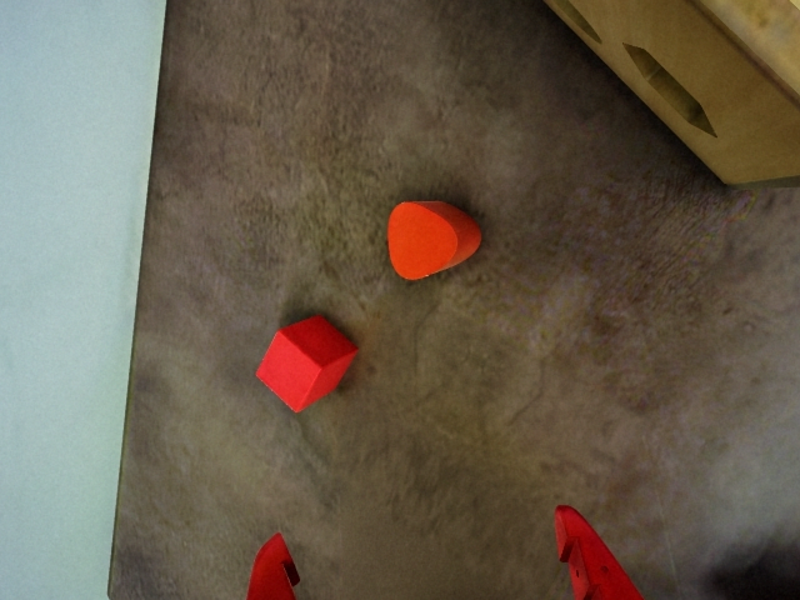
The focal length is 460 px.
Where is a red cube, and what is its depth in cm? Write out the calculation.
Location: (308, 374)
Endpoints: (276, 393), (334, 327)
Span in pixels = √((334 - 276)² + (393 - 327)²) = 88 px
Physical span ≈ 5.2 cm
Distance = focal length · physical span / span in pixels = 460 · 5.2 / 88 = 27.2 cm
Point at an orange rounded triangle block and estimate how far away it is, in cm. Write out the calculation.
Location: (424, 254)
Endpoints: (389, 240), (481, 240)
Span in pixels = 481 - 389 = 92 px
Physical span ≈ 4.8 cm
Distance = focal length · physical span / span in pixels = 460 · 4.8 / 92 = 24.0 cm
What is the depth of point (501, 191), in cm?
23.4
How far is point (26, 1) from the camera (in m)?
0.255
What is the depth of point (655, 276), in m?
0.214
